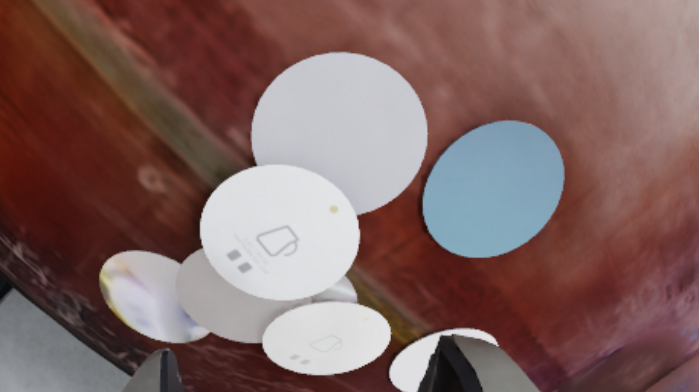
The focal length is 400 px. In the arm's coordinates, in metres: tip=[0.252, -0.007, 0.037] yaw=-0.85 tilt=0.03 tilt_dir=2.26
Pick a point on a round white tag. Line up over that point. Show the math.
Round white tag: pixel (244, 221)
Spot straight below the gripper: (302, 257)
Offset right in the image: about -0.018 m
Offset up in the image: about 0.014 m
Image right, in the arm's axes = (cos(yaw), sin(yaw)) = (cos(-0.85), sin(-0.85)) = (0.660, -0.751)
Image up, in the arm's axes = (-sin(yaw), cos(yaw)) = (0.751, 0.660)
Move = offset right * image right + offset up * image up = -0.018 * (0.660, -0.751) + 0.014 * (0.751, 0.660) = (-0.001, 0.023) m
New position = tip + move = (0.252, -0.007) + (-0.001, 0.023) = (0.251, 0.016) m
Length of the move = sqrt((-0.001)^2 + 0.023^2) = 0.023 m
Lined up before moving (within 0.02 m)? 0.023 >= 0.02, so no
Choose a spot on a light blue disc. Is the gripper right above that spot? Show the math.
Light blue disc: pixel (501, 159)
Spot straight below the gripper: (302, 257)
Offset right in the image: about 0.064 m
Offset up in the image: about 0.036 m
Image right, in the arm's axes = (cos(yaw), sin(yaw)) = (cos(-0.85), sin(-0.85)) = (0.660, -0.751)
Image up, in the arm's axes = (-sin(yaw), cos(yaw)) = (0.751, 0.660)
Move = offset right * image right + offset up * image up = 0.064 * (0.660, -0.751) + 0.036 * (0.751, 0.660) = (0.069, -0.024) m
New position = tip + move = (0.252, -0.007) + (0.069, -0.024) = (0.321, -0.031) m
Length of the move = sqrt(0.069^2 + (-0.024)^2) = 0.073 m
Lined up (within 0.02 m)? 0.073 >= 0.02, so no
